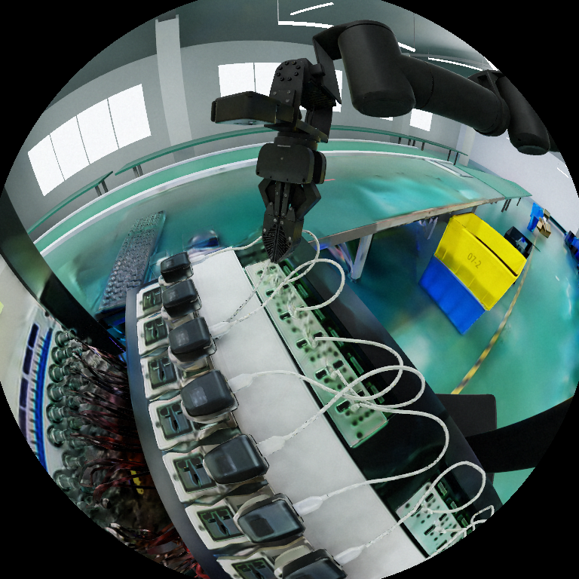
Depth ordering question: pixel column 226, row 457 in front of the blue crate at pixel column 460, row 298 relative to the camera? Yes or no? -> Yes
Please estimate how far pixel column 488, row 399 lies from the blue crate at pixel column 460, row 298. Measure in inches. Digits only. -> 26.6
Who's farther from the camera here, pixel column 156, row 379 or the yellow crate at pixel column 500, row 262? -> yellow crate at pixel column 500, row 262
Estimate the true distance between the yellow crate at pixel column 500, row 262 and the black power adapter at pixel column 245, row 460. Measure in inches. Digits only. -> 51.3
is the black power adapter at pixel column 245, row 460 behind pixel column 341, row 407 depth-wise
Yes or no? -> No
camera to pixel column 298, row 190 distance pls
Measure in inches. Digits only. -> 9.8
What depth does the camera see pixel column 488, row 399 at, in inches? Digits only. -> 22.0
